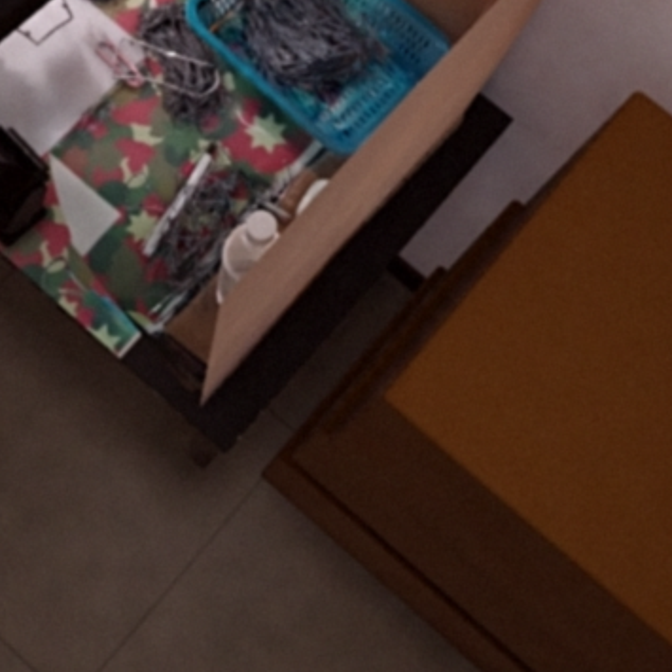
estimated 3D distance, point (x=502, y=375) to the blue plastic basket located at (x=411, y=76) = 52.3 centimeters
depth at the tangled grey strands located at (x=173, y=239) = 127.6 centimeters
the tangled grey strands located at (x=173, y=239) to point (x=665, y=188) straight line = 55.0 centimeters
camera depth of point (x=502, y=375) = 98.6 centimeters
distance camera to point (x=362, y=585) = 197.2 centimeters
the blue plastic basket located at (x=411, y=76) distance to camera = 136.2 centimeters
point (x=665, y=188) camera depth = 104.7 centimeters
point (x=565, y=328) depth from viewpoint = 100.3 centimeters
